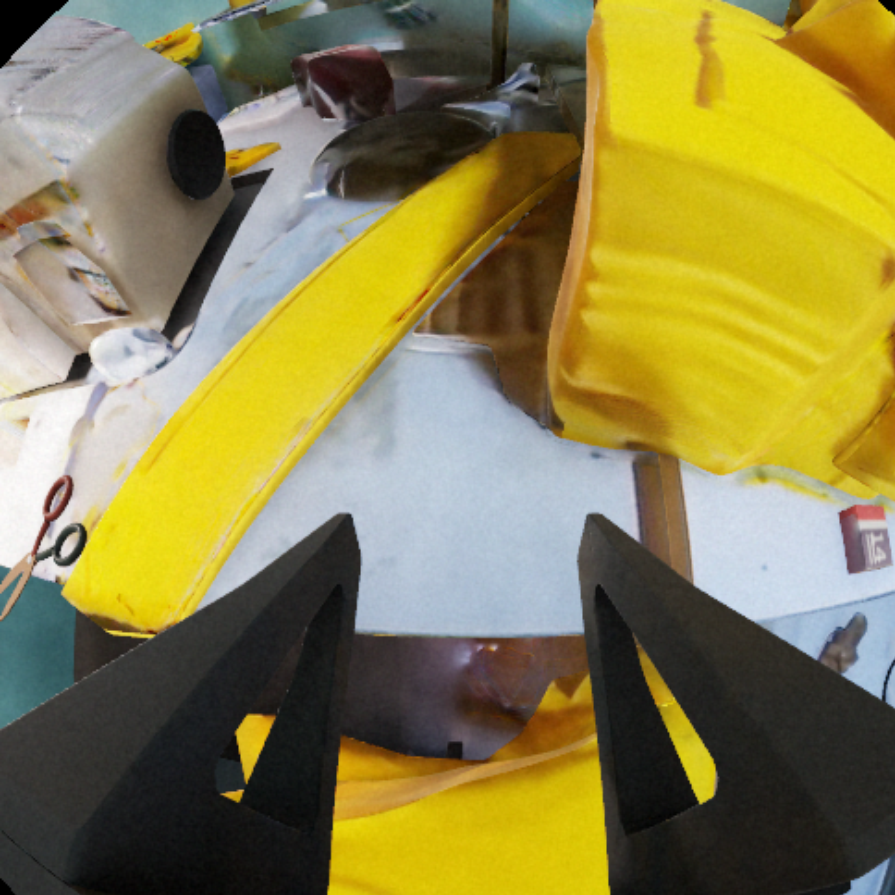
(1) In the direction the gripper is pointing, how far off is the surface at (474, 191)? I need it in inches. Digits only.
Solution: 7.8
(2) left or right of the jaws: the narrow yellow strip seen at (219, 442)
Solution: left
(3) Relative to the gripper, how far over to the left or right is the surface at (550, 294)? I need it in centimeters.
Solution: 3.8 to the right
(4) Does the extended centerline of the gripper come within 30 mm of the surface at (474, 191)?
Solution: No
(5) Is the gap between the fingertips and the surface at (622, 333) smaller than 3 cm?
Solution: No
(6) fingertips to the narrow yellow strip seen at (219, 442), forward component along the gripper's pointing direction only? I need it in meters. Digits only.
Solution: 0.072
